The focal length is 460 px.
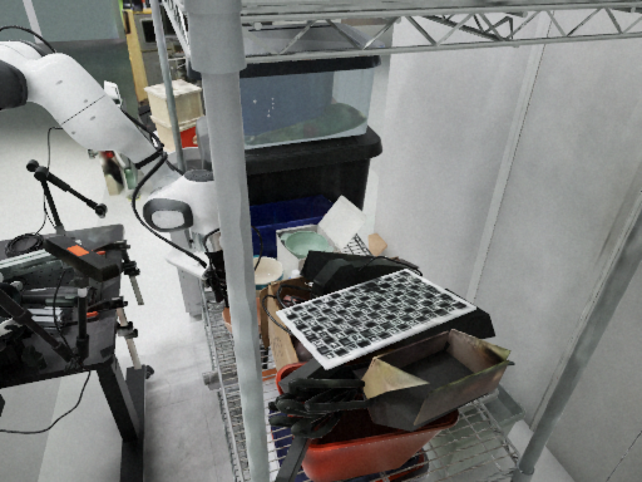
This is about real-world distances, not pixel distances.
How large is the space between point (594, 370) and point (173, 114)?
1627 millimetres

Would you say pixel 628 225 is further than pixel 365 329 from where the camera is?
Yes

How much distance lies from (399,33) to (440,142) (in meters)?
0.567

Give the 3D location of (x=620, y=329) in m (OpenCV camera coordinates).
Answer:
(0.867, 0.256, 1.331)

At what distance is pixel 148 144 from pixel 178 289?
1500 millimetres

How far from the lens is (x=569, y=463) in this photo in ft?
5.330

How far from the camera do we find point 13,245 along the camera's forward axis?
4.622ft

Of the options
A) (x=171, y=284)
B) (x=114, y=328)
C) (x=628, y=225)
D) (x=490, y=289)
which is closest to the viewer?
(x=114, y=328)

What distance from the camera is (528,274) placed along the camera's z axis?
1.633 meters

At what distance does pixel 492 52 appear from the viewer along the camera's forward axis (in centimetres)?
158.8

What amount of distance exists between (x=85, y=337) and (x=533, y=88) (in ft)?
4.717

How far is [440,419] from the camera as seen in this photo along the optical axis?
0.789 meters

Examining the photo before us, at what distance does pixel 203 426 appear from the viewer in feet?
5.799

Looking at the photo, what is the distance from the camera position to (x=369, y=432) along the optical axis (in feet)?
2.704

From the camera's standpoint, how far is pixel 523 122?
1517 millimetres

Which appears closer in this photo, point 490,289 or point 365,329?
point 365,329

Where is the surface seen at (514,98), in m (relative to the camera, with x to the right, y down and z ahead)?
(0.647, -0.476, 1.533)
